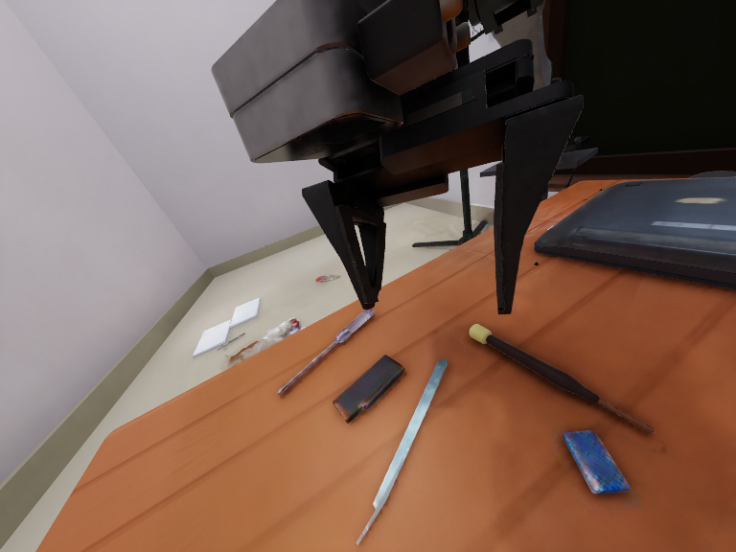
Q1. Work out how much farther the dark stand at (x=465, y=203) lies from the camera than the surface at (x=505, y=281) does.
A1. approx. 96.7 cm

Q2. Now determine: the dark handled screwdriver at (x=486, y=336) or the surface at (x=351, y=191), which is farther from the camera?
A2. the dark handled screwdriver at (x=486, y=336)

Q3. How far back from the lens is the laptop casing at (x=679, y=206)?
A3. approx. 22.5 cm

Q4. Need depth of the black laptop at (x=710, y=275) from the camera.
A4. approx. 16.8 cm

